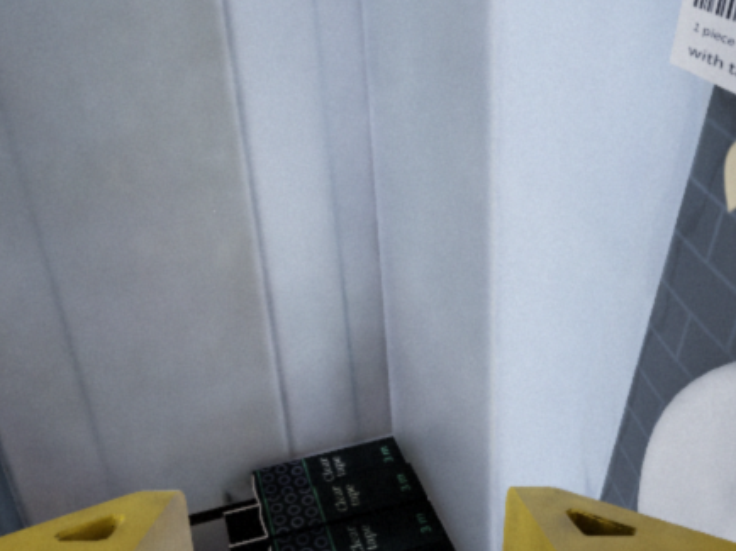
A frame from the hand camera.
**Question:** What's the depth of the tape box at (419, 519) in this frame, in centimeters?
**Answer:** approximately 55.4 cm

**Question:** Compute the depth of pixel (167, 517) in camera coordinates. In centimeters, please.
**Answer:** approximately 8.3 cm

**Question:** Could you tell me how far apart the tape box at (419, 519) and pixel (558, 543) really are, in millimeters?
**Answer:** approximately 503 mm

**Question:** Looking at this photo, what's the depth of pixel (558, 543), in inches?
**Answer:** approximately 2.9 in

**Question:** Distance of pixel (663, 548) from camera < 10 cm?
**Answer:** yep

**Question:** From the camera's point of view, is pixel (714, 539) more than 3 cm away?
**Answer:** yep

